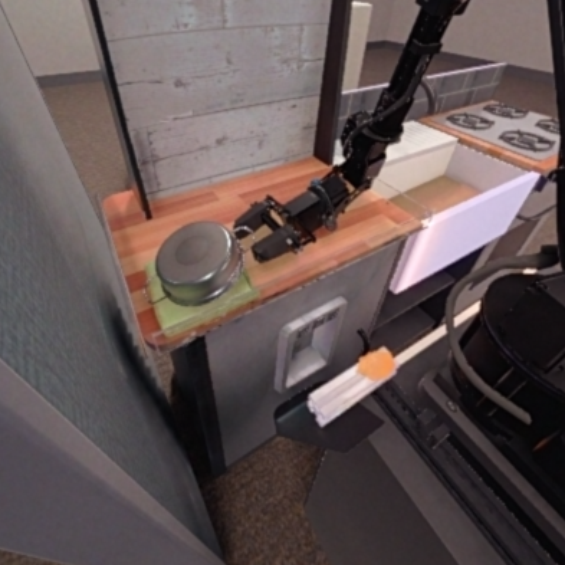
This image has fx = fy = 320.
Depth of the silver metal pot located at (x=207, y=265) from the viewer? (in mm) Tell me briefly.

The silver metal pot located at (x=207, y=265) lies at roughly 315 millimeters from the camera.

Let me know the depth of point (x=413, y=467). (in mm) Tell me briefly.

In camera coordinates, point (x=413, y=467) has a depth of 319 millimeters.

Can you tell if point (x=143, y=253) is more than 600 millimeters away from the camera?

no

